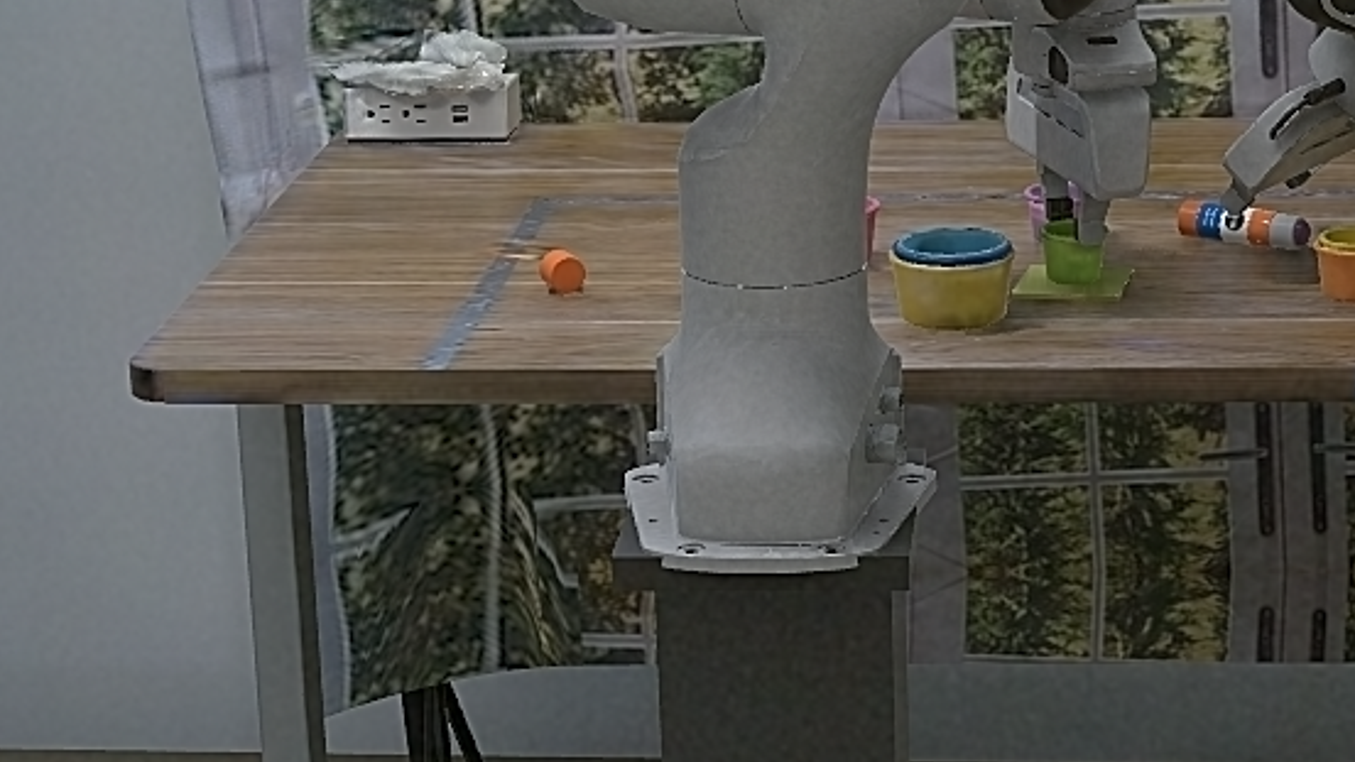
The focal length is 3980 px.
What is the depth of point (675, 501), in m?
2.31
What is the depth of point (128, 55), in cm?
415.8
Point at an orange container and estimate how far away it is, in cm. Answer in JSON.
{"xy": [1343, 282], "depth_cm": 280.2}
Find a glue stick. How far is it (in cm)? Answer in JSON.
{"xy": [1294, 229], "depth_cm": 293.7}
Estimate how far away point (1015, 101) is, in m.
2.90
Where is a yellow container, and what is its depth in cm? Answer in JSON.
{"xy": [969, 295], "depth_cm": 275.4}
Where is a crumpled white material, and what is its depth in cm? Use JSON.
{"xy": [442, 52], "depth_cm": 334.5}
